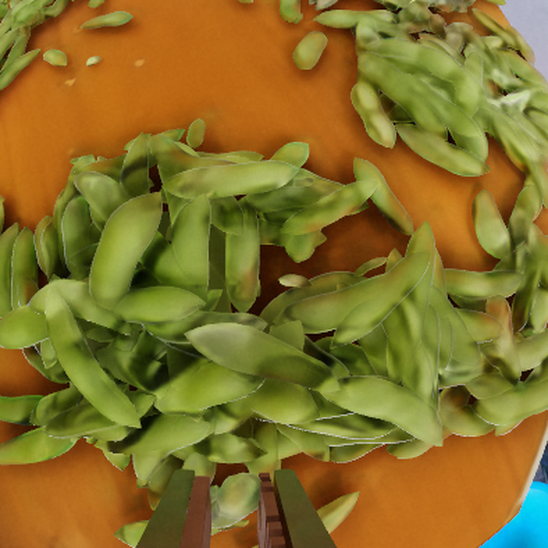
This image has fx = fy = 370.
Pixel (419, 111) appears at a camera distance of 13.3cm.
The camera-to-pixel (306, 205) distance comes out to 12.6cm.
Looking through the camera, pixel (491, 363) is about 11.4cm away.
